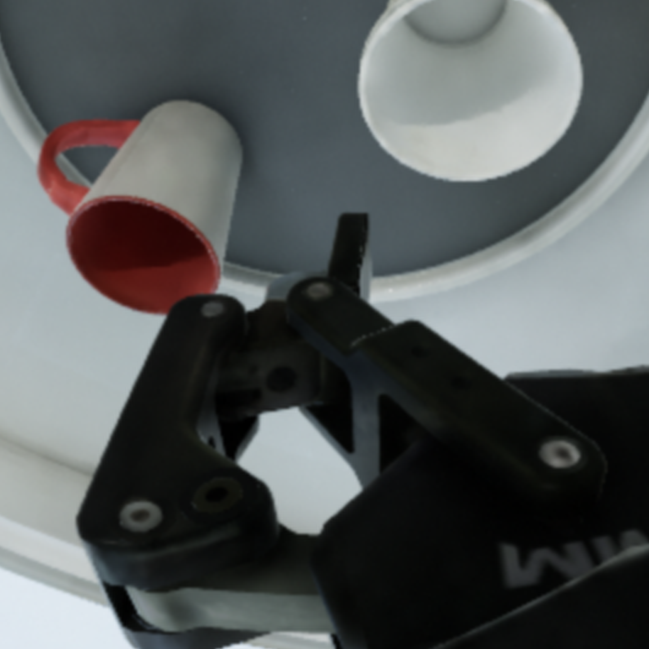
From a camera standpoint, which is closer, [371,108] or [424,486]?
[424,486]

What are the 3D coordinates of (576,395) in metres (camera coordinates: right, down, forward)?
(0.037, 0.011, 0.093)

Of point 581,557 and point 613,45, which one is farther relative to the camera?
point 613,45

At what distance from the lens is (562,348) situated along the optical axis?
58.2 centimetres

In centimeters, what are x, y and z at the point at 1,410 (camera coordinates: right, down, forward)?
(-40.7, 12.1, 76.9)

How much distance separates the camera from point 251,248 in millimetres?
484

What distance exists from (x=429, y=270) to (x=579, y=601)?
0.452 metres

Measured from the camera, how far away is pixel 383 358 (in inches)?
3.70

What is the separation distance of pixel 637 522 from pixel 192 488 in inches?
2.11

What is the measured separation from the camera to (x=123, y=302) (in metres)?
0.379

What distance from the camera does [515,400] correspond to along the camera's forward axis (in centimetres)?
8.3

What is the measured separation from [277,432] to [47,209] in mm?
346

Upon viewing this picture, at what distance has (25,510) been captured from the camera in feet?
2.614

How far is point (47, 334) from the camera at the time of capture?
634 millimetres

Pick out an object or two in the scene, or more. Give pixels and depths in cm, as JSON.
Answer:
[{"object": "paper cup", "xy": [508, 74], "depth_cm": 29.4}]

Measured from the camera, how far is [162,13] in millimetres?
348

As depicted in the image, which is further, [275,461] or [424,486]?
[275,461]

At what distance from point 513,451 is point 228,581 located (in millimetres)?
38
